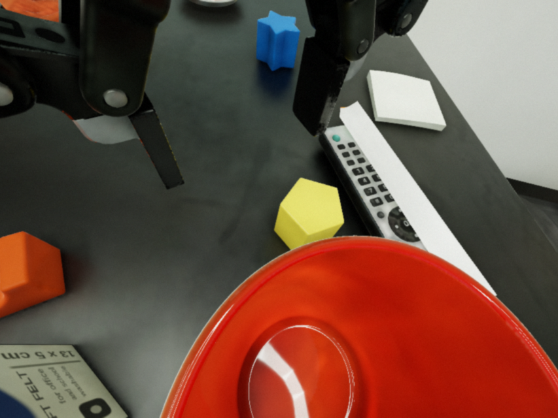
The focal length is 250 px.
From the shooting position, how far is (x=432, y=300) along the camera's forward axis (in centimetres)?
7.3

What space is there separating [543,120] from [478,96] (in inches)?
12.26

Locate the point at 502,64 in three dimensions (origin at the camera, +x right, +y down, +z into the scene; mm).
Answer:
(801, -517, 825)

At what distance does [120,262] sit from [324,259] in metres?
0.150

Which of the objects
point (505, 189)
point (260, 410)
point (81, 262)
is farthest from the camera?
point (505, 189)

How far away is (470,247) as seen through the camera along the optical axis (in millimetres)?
196

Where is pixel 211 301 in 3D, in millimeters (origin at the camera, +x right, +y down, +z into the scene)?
(-41, 58, 157)

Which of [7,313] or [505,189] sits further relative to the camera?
[505,189]

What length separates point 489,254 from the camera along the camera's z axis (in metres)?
0.195

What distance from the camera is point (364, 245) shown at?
0.209 feet

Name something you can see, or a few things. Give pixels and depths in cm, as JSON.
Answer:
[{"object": "yellow pentagonal block", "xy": [313, 208], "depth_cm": 15.0}, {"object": "blue block", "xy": [279, 49], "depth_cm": 25.9}, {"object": "long white strip", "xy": [424, 214], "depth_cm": 17.4}, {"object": "white square slab", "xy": [388, 93], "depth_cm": 27.0}]

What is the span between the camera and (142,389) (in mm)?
133

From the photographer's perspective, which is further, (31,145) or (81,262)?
(31,145)

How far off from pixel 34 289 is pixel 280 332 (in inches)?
5.05

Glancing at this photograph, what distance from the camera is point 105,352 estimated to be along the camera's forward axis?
13.9 centimetres

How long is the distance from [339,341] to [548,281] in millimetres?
194

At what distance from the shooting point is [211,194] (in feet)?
0.633

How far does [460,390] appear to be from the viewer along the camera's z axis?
0.074m
